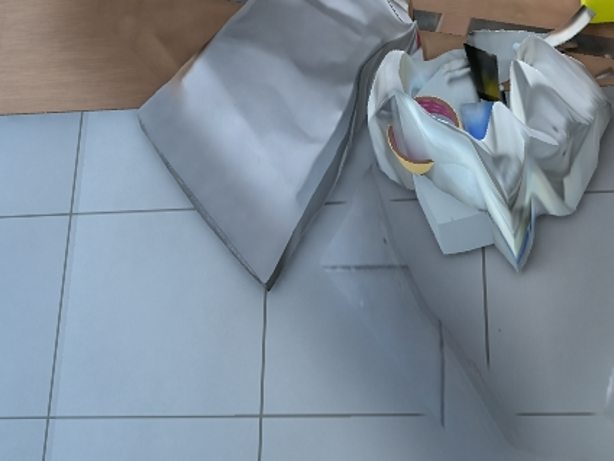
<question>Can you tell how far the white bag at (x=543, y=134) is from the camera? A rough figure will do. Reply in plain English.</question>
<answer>Depth: 45 inches.</answer>
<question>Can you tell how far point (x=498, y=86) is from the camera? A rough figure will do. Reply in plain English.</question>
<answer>Depth: 48 inches.</answer>
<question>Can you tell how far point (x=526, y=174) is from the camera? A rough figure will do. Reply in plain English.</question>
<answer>Depth: 45 inches.</answer>
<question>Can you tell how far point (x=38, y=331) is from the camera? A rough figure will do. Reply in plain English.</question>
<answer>Depth: 51 inches.</answer>
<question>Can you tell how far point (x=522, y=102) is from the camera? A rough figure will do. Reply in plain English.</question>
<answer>Depth: 46 inches.</answer>
